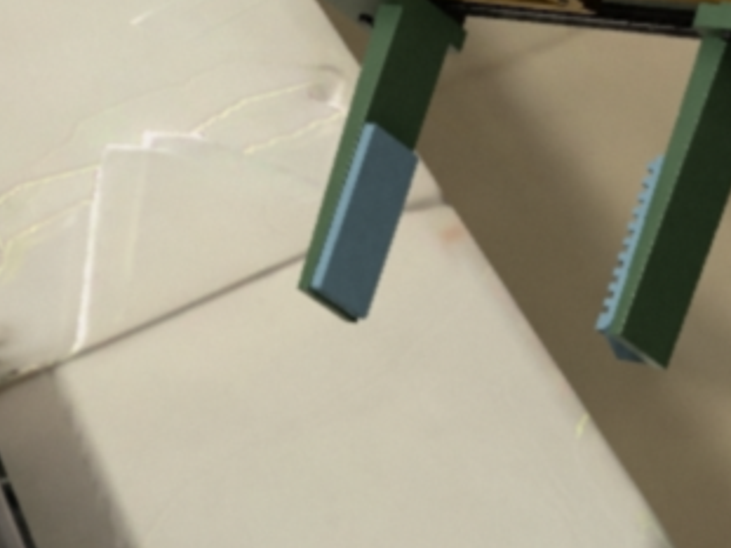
I'd like to know how much farther point (x=555, y=252) is than point (x=668, y=15) from where the camera is.

Approximately 122 cm

Which of these is closer to the viewer: point (x=10, y=165) or point (x=577, y=71)?

Point (x=10, y=165)

How long would a straight line from point (x=10, y=165) to point (x=555, y=252) be?

Approximately 88 cm

